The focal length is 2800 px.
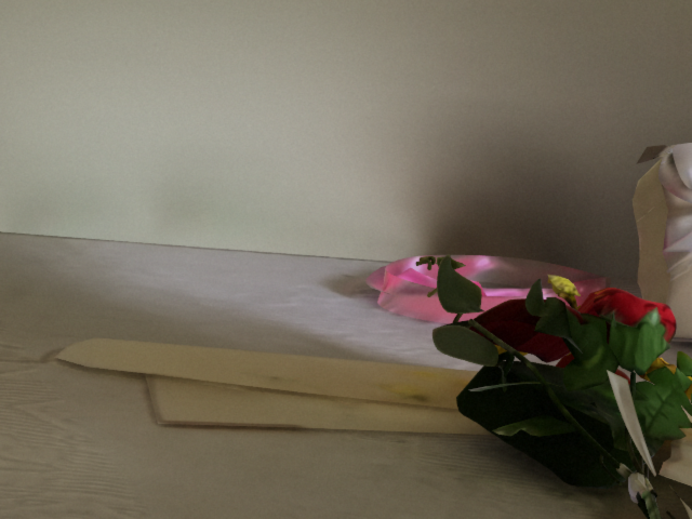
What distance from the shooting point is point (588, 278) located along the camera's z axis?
188.0cm

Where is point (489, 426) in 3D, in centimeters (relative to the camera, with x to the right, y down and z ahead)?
(7.8, 9.1, 151.9)

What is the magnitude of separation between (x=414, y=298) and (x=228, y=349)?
183 mm

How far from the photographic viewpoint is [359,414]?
5.199 ft

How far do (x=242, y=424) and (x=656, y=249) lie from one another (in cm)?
37.8

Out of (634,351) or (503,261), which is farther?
(503,261)

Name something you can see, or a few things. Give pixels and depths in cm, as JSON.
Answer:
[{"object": "folded beige sheet", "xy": [185, 380], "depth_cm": 163.1}]

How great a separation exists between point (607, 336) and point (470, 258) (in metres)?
0.39

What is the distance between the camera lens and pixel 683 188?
1.76 meters

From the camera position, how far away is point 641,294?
184.5 centimetres

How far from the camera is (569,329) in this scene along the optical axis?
1.49 meters

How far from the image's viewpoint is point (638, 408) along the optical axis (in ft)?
4.88

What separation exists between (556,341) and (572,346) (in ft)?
0.08

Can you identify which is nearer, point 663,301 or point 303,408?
point 303,408

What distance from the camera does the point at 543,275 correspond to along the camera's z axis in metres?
1.90

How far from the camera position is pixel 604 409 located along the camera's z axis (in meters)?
1.49

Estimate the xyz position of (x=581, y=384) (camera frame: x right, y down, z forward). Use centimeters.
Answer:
(12.3, 6.6, 147.0)

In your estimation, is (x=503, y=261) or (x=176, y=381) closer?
(x=176, y=381)
